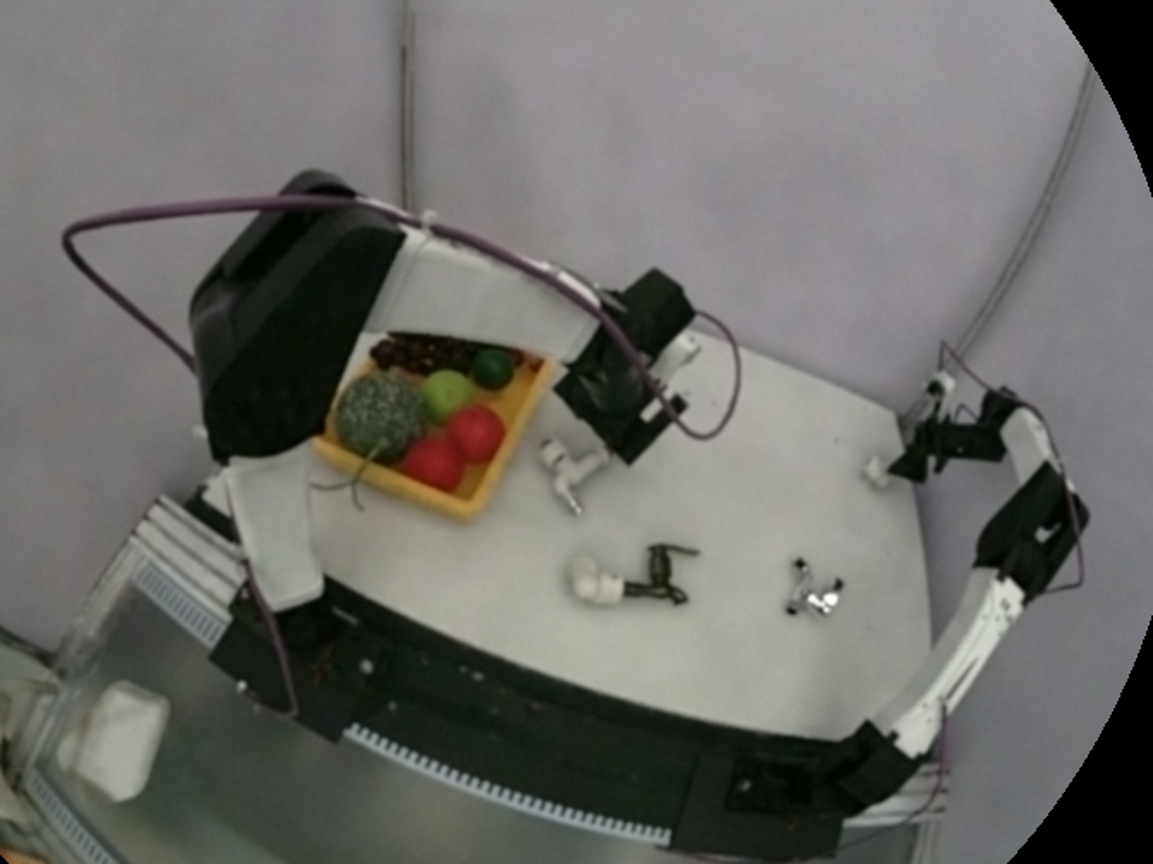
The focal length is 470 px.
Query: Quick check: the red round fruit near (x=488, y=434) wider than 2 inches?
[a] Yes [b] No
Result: [a]
